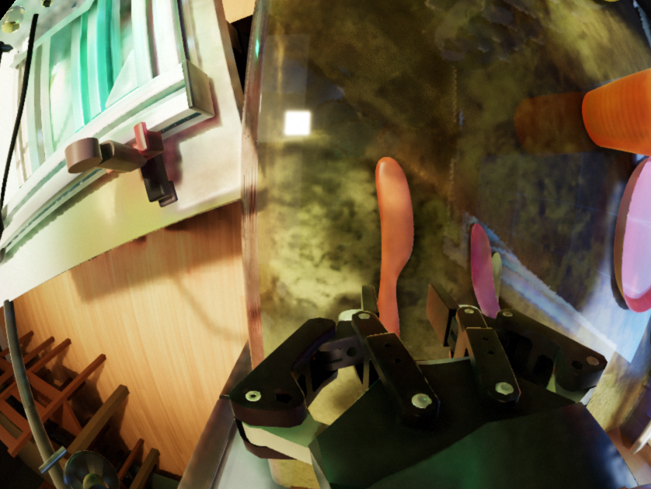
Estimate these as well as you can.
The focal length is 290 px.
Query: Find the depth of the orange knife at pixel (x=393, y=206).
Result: ~0.186 metres
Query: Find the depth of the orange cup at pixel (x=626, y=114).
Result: ~0.108 metres
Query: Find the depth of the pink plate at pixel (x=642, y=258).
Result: ~0.183 metres
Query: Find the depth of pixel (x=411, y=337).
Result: ~0.215 metres
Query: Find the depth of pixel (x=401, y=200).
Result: ~0.185 metres
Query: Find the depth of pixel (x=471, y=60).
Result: ~0.162 metres
